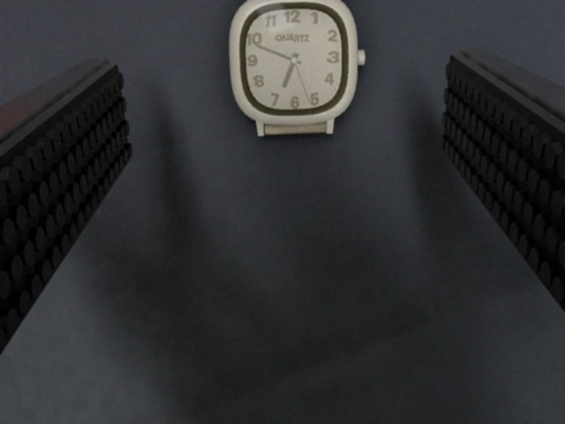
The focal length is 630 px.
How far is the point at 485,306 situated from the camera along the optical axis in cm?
18.6

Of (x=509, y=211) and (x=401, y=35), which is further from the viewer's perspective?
(x=401, y=35)

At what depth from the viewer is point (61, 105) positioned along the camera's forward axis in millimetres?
94

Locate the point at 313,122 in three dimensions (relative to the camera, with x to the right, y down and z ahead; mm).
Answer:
(9, -24, 172)

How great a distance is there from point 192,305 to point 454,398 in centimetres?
8.3

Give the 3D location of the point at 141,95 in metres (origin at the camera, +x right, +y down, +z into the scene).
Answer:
(-0.041, -0.034, 0.183)

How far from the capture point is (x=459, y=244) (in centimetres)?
18.5

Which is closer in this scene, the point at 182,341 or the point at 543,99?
the point at 543,99

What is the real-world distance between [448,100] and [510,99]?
3.1cm

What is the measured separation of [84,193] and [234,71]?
7.6 centimetres

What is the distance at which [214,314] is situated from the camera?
0.187m

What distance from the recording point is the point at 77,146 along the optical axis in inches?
3.79

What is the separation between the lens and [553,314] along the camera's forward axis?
0.186 m

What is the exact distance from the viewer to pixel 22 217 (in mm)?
76

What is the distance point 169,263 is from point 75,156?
94 millimetres

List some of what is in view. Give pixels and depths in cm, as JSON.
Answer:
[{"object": "cream wristwatch", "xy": [292, 39], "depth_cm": 16.4}]

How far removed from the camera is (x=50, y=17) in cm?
18.2
